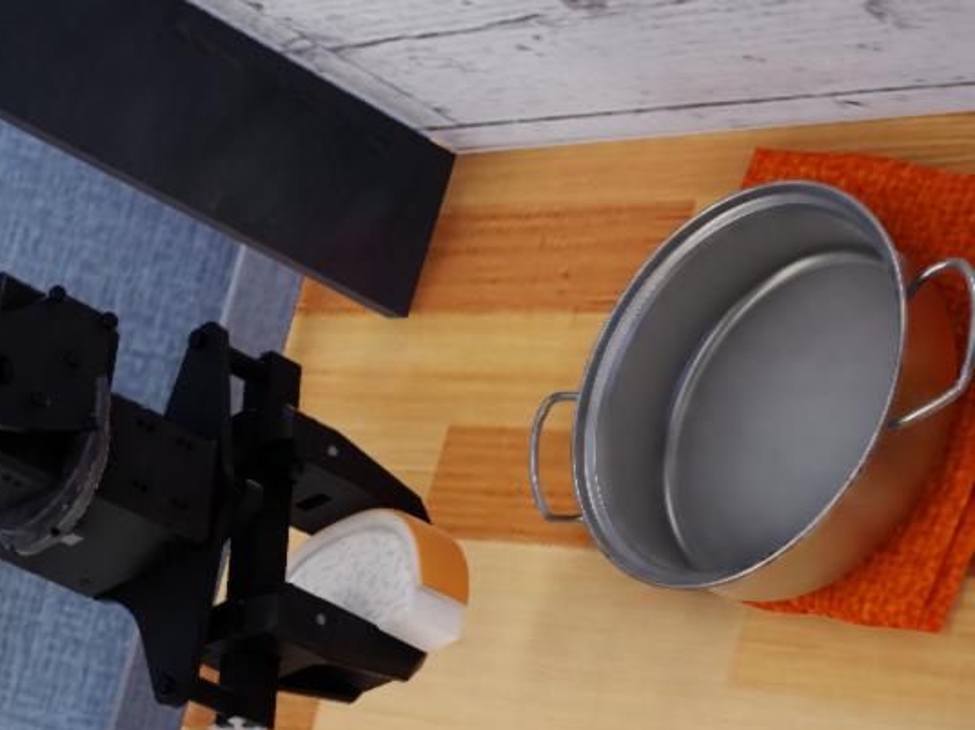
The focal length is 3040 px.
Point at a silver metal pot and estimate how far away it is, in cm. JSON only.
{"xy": [699, 460], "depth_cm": 76.9}
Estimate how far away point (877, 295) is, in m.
0.743
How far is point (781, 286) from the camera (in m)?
0.770
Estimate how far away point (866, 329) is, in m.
0.742
